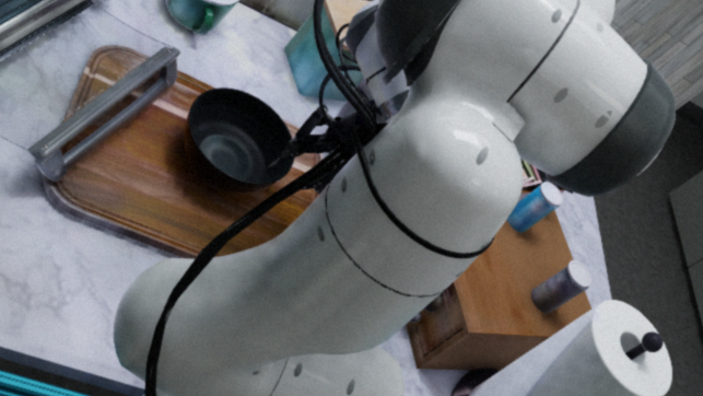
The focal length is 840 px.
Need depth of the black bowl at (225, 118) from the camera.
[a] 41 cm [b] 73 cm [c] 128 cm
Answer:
[c]
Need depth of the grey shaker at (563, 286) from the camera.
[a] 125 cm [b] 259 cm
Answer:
[a]
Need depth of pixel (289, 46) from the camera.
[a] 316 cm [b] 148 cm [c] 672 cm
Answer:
[b]
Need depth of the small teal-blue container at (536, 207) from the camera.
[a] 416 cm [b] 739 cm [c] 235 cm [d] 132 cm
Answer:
[d]
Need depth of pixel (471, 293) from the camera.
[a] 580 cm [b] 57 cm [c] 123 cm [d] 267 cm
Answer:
[c]
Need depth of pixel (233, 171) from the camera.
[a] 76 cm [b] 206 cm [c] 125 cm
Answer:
[c]
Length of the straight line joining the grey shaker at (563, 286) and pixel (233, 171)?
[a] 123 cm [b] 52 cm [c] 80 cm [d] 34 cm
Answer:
[b]
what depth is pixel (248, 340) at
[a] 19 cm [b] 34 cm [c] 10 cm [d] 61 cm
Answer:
[d]
